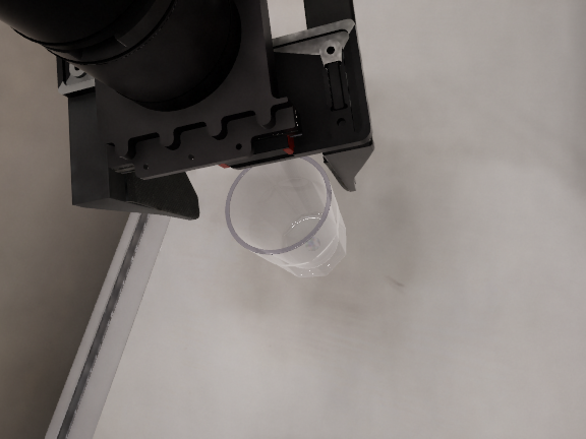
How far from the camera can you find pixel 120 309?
43.6 cm

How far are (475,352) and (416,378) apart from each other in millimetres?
38

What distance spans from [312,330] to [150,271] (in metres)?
0.146

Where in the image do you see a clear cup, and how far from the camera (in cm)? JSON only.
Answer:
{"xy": [283, 202], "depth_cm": 37.6}

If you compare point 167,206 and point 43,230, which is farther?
point 43,230

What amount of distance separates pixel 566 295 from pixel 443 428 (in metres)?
0.105

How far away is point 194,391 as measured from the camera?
1.240 feet

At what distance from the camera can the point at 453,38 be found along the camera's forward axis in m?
0.420

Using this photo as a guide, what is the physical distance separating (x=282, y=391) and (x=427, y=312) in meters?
0.104

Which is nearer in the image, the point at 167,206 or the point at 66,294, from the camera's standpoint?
the point at 167,206

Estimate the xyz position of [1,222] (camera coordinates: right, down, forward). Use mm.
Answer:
(-195, 2, 387)

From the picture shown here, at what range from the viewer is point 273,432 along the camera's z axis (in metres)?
0.351

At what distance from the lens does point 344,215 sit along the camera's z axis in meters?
0.392

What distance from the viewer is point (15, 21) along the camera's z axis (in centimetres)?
15.4

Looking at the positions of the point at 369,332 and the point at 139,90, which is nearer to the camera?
the point at 139,90

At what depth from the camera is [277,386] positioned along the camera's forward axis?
1.186 ft

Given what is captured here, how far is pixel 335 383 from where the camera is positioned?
0.350 m

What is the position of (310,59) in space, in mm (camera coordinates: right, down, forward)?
(7, -64, 228)
